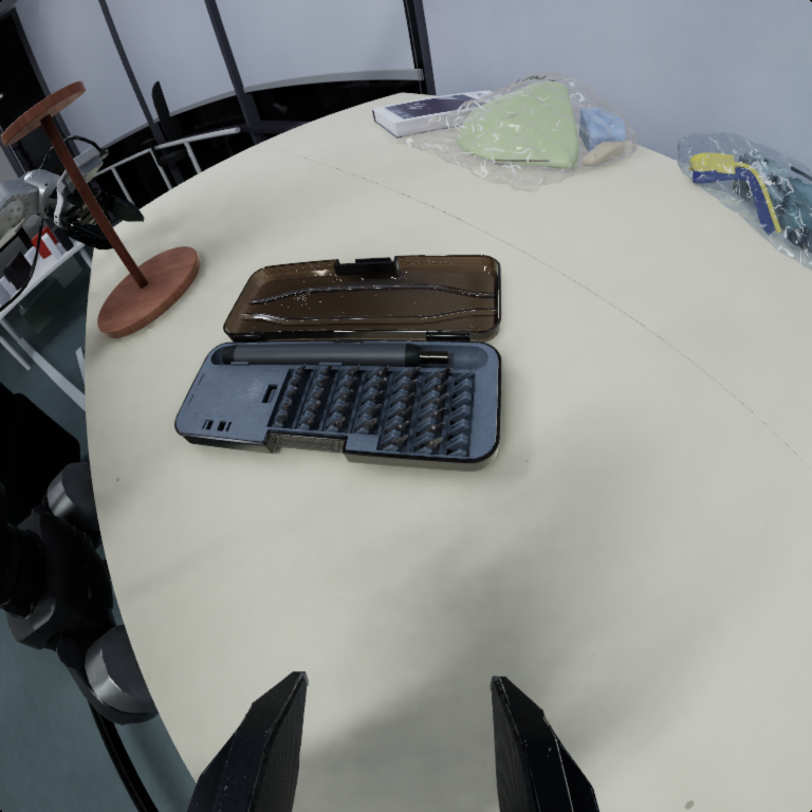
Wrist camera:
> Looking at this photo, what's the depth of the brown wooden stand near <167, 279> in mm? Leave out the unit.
359
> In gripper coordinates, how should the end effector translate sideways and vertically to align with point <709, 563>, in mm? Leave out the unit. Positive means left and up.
(-159, -22)
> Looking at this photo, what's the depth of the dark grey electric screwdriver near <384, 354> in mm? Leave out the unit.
228
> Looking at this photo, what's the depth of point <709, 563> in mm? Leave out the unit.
150
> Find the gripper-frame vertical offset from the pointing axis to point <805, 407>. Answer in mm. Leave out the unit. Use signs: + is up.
47
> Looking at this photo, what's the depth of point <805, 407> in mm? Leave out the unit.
181
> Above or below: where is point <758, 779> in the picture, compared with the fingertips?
below
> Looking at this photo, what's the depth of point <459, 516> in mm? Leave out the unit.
191
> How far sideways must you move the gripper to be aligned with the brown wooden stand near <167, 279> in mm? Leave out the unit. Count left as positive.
256
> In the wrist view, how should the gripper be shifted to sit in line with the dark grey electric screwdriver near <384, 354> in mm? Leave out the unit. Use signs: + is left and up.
(10, 64)
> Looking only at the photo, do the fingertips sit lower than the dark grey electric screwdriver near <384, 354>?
yes
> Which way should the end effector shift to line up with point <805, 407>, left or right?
right
